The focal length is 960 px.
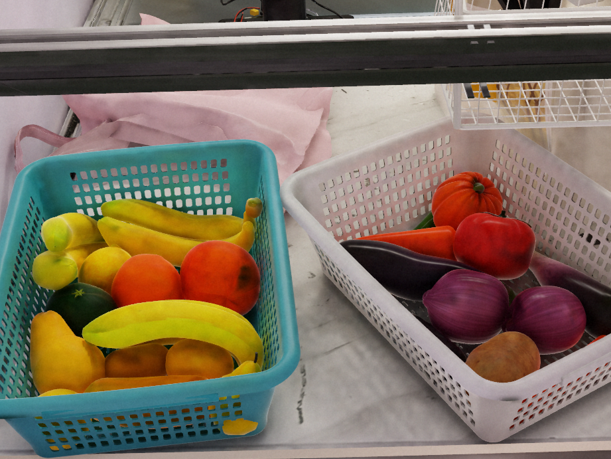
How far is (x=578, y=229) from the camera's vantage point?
0.921m

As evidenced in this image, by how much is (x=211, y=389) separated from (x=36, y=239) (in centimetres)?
31.2

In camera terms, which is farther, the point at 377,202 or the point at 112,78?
the point at 377,202

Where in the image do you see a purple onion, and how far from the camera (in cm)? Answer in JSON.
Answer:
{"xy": [533, 307], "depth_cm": 83.3}

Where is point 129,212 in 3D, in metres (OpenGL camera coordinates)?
(-0.180, 0.017, -0.979)

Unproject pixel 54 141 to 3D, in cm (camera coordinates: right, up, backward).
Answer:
(-29.3, 10.3, -111.9)

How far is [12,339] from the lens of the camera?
2.711 ft

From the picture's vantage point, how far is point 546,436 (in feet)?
2.632

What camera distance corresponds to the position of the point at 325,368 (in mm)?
877

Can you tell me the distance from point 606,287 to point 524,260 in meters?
0.082

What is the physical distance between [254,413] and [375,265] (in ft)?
0.676

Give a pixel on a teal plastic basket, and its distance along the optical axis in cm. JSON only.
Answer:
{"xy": [282, 347], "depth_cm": 75.9}

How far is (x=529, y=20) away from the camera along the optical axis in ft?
1.801

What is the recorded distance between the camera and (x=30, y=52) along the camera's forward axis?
547 mm

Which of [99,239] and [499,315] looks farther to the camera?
[99,239]

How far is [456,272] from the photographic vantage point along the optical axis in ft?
2.857

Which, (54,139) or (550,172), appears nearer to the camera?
(550,172)

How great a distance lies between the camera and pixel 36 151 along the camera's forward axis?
1.206m

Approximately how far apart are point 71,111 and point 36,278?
1.739 ft

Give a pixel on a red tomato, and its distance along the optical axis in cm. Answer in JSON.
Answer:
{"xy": [475, 245], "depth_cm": 91.3}

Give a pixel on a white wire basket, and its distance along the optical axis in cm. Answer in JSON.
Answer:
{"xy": [457, 123], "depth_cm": 60.2}
